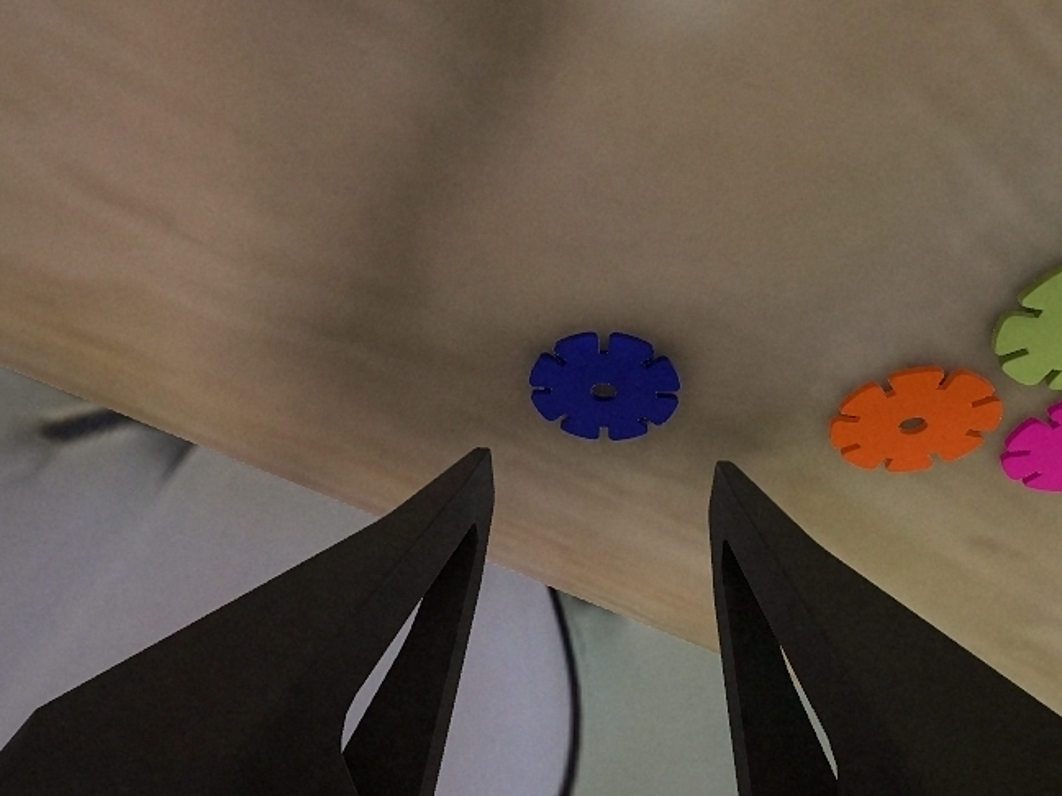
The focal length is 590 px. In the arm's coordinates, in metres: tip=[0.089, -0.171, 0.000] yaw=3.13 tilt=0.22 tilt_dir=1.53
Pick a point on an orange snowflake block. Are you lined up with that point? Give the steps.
Orange snowflake block: pixel (959, 400)
Spot straight below the gripper: (605, 405)
Offset right in the image: about 0.072 m
Offset up in the image: about 0.007 m
Image right, in the arm's axes = (cos(yaw), sin(yaw)) = (cos(3.13), sin(3.13)) = (-1.000, 0.012)
Image up, in the arm's axes = (-sin(yaw), cos(yaw)) = (-0.012, -1.000)
Move = offset right * image right + offset up * image up = 0.072 * (-1.000, 0.012) + 0.007 * (-0.012, -1.000) = (-0.072, -0.006) m
New position = tip + move = (0.089, -0.171) + (-0.072, -0.006) = (0.017, -0.177) m
Distance to move = sqrt((-0.072)^2 + (-0.006)^2) = 0.072 m
Lined up (within 0.02 m)? 0.072 >= 0.02, so no
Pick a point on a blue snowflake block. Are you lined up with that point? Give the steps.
Blue snowflake block: pixel (597, 366)
Spot straight below the gripper: (605, 405)
Offset right in the image: about -0.001 m
Offset up in the image: about 0.012 m
Image right, in the arm's axes = (cos(yaw), sin(yaw)) = (cos(3.13), sin(3.13)) = (-1.000, 0.012)
Image up, in the arm's axes = (-sin(yaw), cos(yaw)) = (-0.012, -1.000)
Move = offset right * image right + offset up * image up = -0.001 * (-1.000, 0.012) + 0.012 * (-0.012, -1.000) = (0.001, -0.012) m
New position = tip + move = (0.089, -0.171) + (0.001, -0.012) = (0.090, -0.183) m
Distance to move = sqrt(0.001^2 + (-0.012)^2) = 0.012 m
Lined up (within 0.02 m)? 0.012 < 0.02, so yes
